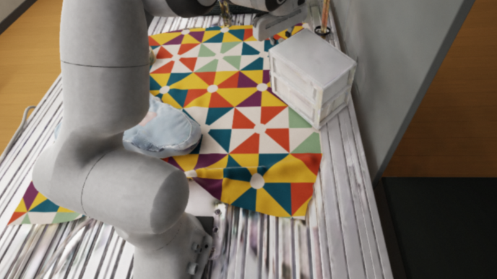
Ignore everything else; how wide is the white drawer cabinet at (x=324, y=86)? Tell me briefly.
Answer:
31.7 cm wide.
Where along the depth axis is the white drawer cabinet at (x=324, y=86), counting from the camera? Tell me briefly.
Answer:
About 76.0 cm.
